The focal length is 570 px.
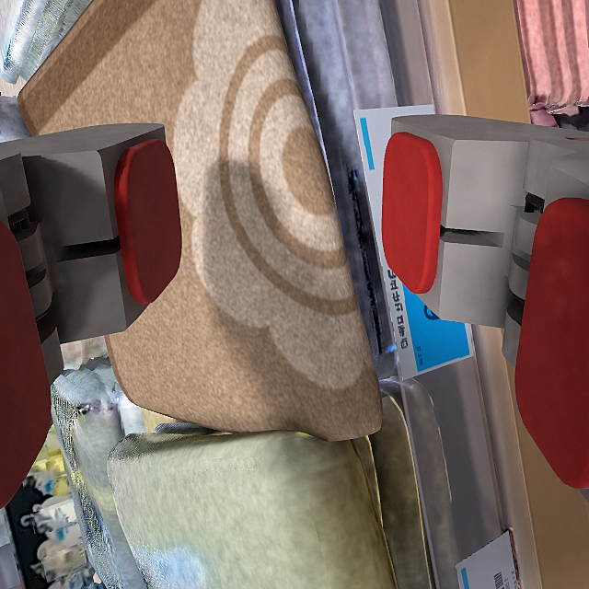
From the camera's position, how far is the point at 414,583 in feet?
0.772

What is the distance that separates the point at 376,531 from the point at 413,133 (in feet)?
0.380

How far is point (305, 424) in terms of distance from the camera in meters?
0.171

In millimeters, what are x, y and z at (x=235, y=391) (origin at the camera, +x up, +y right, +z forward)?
(-32, -20, 190)

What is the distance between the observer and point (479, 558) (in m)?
0.218

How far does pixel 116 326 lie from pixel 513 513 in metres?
0.183

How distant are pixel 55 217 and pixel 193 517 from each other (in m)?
0.137

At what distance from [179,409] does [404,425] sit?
91 mm

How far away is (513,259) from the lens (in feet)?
0.314

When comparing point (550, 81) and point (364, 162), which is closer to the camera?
point (364, 162)

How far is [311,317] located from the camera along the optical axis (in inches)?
6.51

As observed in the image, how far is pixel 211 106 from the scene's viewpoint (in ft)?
0.578

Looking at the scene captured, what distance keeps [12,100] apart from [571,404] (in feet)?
1.124

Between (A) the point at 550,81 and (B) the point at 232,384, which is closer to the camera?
(B) the point at 232,384

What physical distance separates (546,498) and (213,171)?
0.576ft

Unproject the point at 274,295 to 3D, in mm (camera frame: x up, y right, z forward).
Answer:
(0, -6, 169)

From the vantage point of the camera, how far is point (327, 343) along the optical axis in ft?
0.539

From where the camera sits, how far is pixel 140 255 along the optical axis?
0.357 ft

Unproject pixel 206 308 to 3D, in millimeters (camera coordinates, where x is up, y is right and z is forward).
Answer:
(-5, -29, 190)

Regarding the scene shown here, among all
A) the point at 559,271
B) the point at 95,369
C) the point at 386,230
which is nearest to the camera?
the point at 559,271

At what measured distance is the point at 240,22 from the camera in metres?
0.170

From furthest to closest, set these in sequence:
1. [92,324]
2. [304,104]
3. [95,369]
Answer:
1. [95,369]
2. [304,104]
3. [92,324]

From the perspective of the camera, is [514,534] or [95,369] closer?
[514,534]
